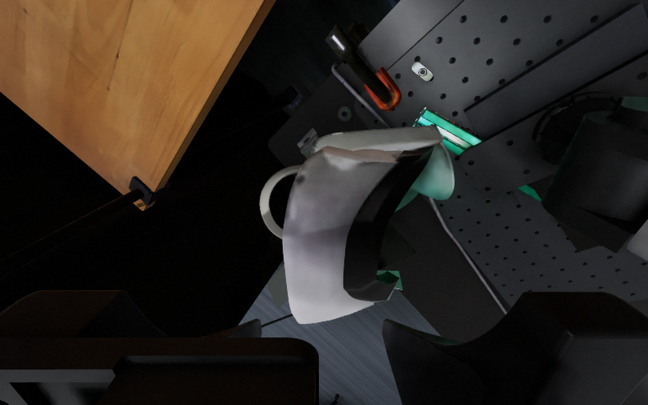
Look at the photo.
[request] Find the depth of the curved white shell @ (328, 245).
[reply] 172 mm.
[request] Between the point at (260, 168) and the point at (146, 0), what's closest to the camera?
[reply] The point at (146, 0).
[request] how far away is the point at (577, 41) from the camera in this shot
[reply] 226 mm.
